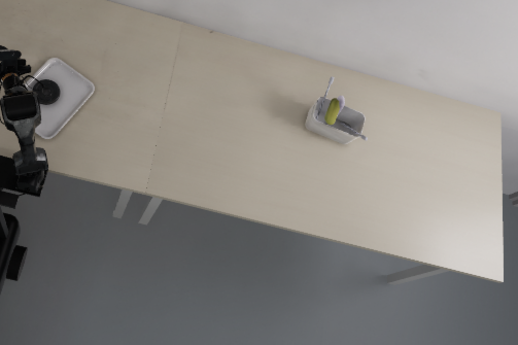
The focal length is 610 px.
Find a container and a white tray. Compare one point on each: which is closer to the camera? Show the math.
Container: at (338, 125), depth: about 232.1 cm
White tray: at (55, 114), depth: about 208.2 cm
Depths: 208.2 < 232.1
Closer to the camera: white tray
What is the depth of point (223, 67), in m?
2.306
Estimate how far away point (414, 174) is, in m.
2.319
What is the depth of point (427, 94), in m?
2.474
